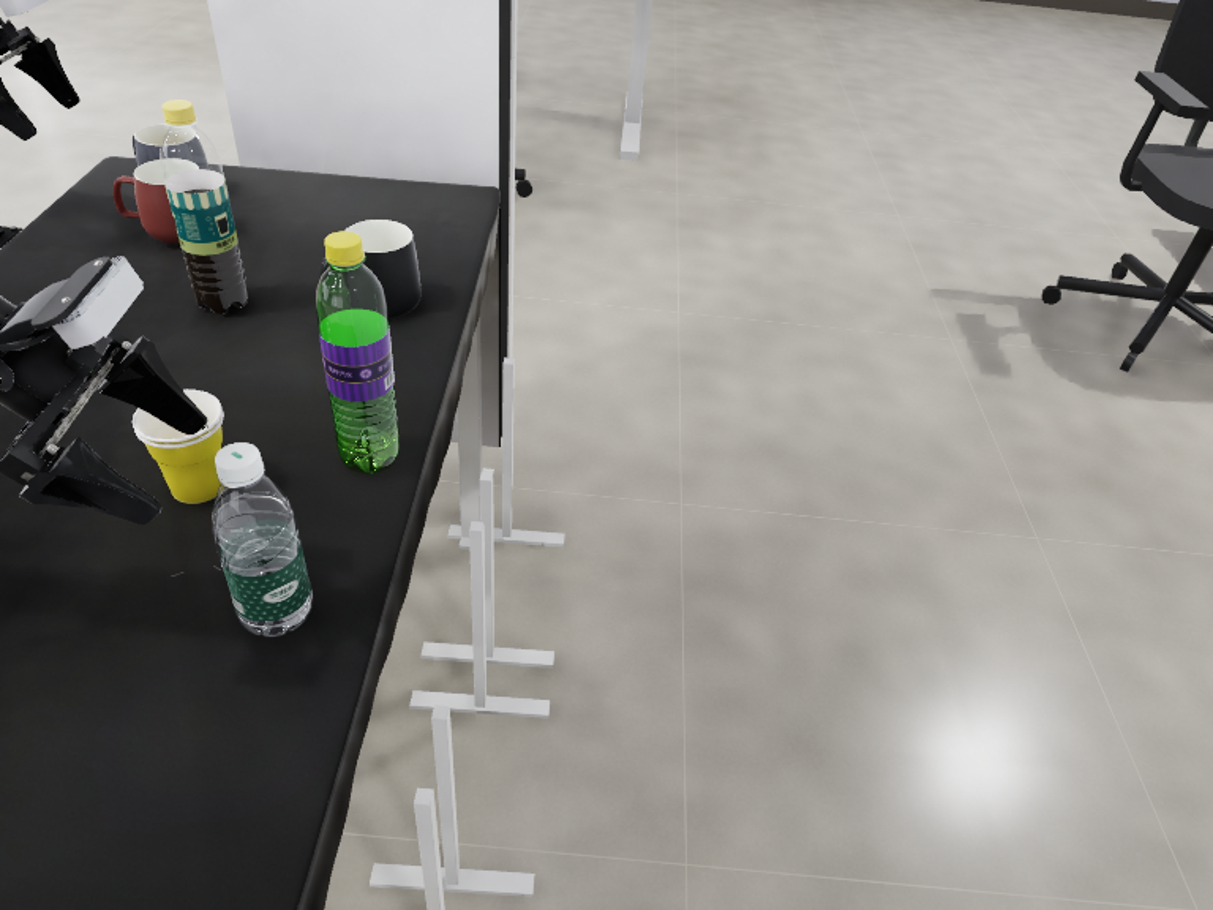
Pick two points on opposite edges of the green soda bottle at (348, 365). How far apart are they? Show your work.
Physical size ≈ 6.1 cm
Edges: (324, 368), (393, 360)
Size in the image = √((393 − 324)² + (368 − 360)²) = 69 px
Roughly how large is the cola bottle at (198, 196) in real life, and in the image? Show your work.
Physical size ≈ 21.3 cm
Edges: (181, 126), (227, 311)
Size in the image = √((227 − 181)² + (311 − 126)²) = 191 px
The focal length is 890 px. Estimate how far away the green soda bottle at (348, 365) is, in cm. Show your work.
Depth = focal length × physical size ÷ size in the image = 890 × 6.1 ÷ 69 = 78.7 cm
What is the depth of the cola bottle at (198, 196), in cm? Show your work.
Depth = focal length × physical size ÷ size in the image = 890 × 21.3 ÷ 191 = 99.3 cm
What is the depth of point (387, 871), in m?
1.314
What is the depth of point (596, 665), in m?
1.630
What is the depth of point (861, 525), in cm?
196.7
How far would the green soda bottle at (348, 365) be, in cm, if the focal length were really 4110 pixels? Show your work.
Depth = focal length × physical size ÷ size in the image = 4110 × 6.1 ÷ 69 = 363.3 cm
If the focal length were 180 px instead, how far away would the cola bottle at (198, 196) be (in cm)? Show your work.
Depth = focal length × physical size ÷ size in the image = 180 × 21.3 ÷ 191 = 20.1 cm
